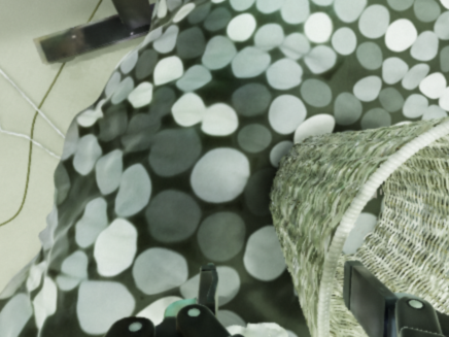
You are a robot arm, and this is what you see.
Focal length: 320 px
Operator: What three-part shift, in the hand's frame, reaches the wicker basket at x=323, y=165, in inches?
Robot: Right 2.8 in, up 1.4 in, forward 5.7 in.
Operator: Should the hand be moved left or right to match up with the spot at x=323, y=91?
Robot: Right.
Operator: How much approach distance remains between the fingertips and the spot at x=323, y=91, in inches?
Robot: 12.3 in.
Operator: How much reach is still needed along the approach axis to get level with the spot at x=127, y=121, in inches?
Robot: 15.7 in.
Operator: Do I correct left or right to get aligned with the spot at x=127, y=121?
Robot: Left.
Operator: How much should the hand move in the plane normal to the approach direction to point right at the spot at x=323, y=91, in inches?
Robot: Right 4.9 in, up 4.7 in.
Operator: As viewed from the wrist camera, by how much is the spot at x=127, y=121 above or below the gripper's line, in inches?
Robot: Up 3.1 in.
